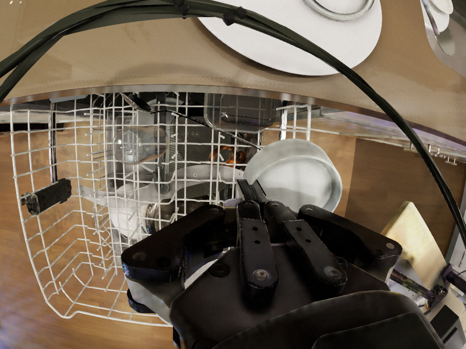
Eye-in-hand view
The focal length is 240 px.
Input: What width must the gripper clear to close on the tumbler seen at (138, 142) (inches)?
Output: roughly 2.5 inches
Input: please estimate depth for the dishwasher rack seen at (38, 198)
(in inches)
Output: roughly 16.2 inches
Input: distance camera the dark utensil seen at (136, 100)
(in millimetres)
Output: roughly 460 millimetres
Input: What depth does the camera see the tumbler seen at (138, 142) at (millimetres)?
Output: roughly 366 millimetres
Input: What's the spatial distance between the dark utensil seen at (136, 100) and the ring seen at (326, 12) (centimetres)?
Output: roughly 39.4 centimetres
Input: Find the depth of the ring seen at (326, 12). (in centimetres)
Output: roughly 15.7 centimetres
